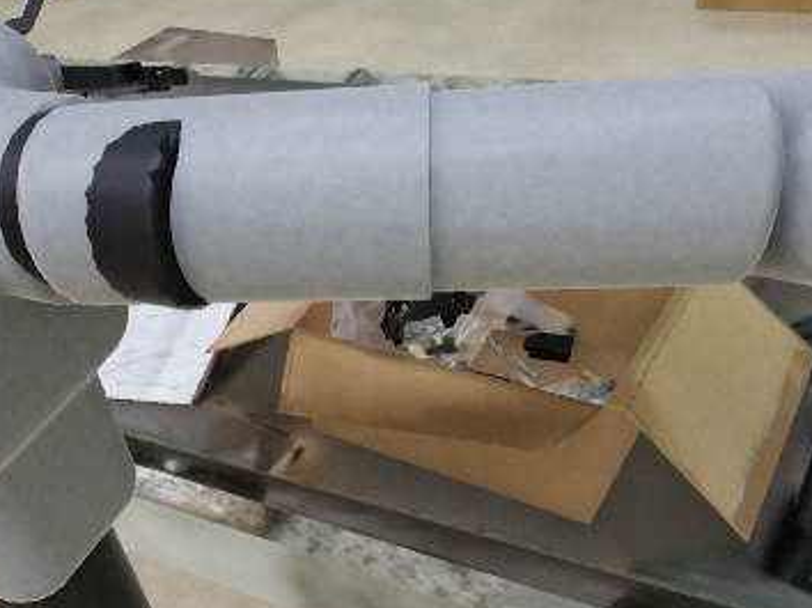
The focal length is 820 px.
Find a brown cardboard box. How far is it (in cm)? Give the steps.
Pixel: (686, 395)
Edge pixels: (287, 364), (793, 415)
Size in pixels = √((793 − 287)² + (415 − 364)²) = 509 px
Real size ≈ 43.8 cm
Depth = focal length × real size ÷ size in pixels = 820 × 43.8 ÷ 509 = 70.6 cm
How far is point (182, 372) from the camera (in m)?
0.944
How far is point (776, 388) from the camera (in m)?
0.711
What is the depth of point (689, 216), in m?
0.305
